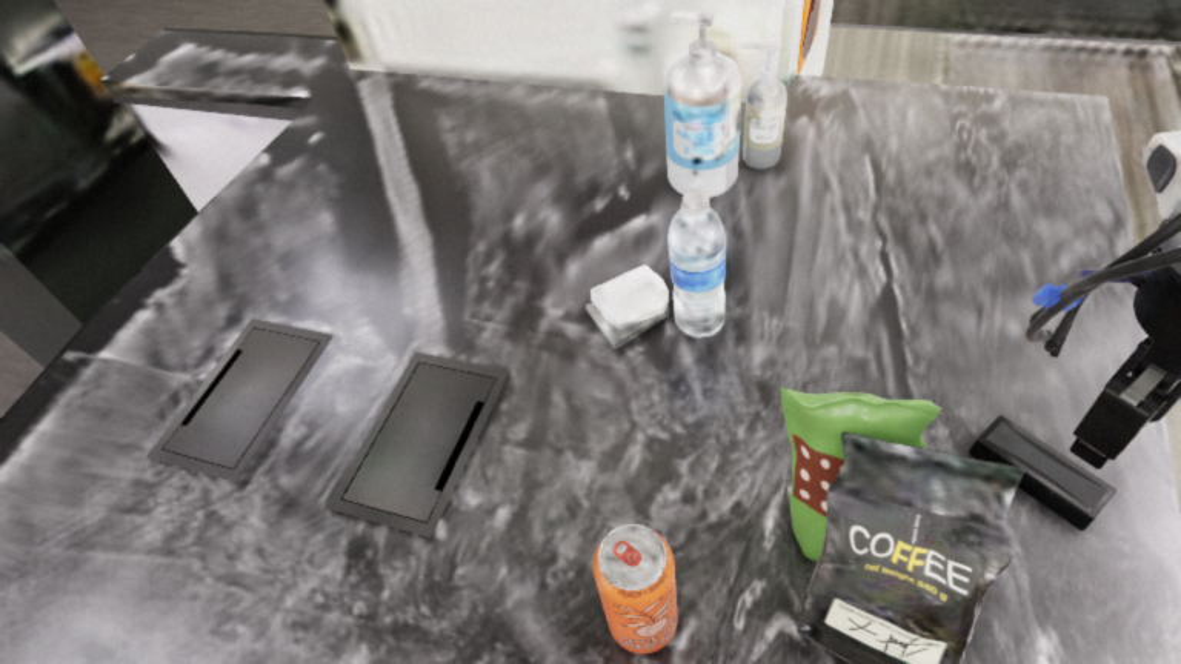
how wide would u say the clear water bottle at <705, 248> is
Report lengths in cm.
approx. 6.2cm
Depth of the clear water bottle at <705, 248> from the viewer, in cm?
approx. 78.7cm
